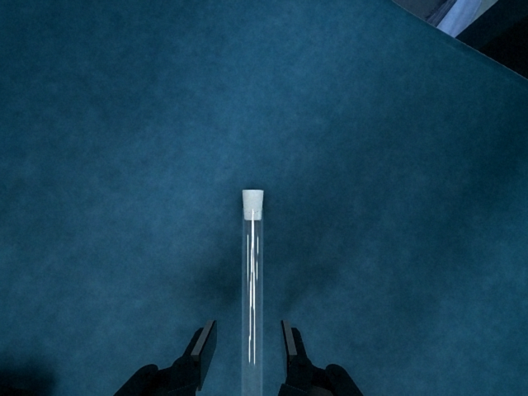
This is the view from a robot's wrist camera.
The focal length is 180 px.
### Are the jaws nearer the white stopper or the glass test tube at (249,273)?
glass test tube

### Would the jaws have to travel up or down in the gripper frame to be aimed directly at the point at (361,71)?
up

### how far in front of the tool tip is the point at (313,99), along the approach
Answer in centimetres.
3.3

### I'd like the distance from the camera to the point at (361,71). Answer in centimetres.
18.7

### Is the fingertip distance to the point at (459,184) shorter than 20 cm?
Nope

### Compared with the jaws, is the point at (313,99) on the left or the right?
right

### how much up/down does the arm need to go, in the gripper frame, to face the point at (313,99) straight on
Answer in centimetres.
up by 21.0

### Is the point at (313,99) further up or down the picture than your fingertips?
Up

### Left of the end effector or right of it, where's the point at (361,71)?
right

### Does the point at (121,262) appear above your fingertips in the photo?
Yep

